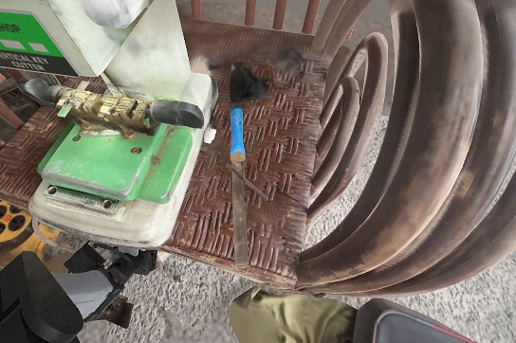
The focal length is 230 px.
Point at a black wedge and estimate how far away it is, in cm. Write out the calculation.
Pixel: (243, 89)
Opposite edges: (229, 82), (273, 82)
Apparent span = 273 - 229 = 44 px
True span ~ 8.5 cm
Depth = focal length * true span / apparent span = 230 * 8.5 / 44 = 44.4 cm
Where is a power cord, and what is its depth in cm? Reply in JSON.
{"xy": [37, 229], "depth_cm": 34.9}
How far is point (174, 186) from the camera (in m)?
0.294
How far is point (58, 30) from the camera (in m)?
0.161
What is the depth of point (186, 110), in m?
0.254
